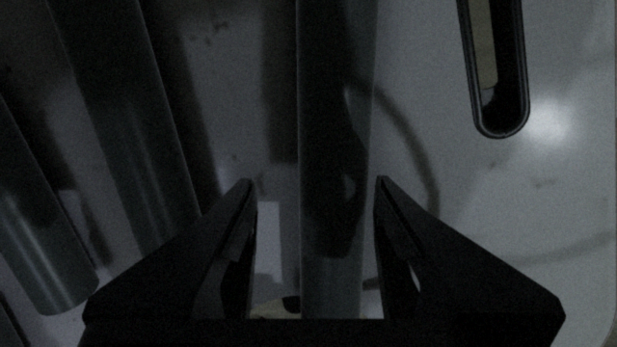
How far do the fingertips need to slide left or right to match up with the surface at (188,51)?
4.7 centimetres to the left

Based on this wrist cam shot, is the surface at (77,309) left of where the TCP is now?
Yes

Looking at the gripper, is the surface at (592,161) off to its left or its right?
Right

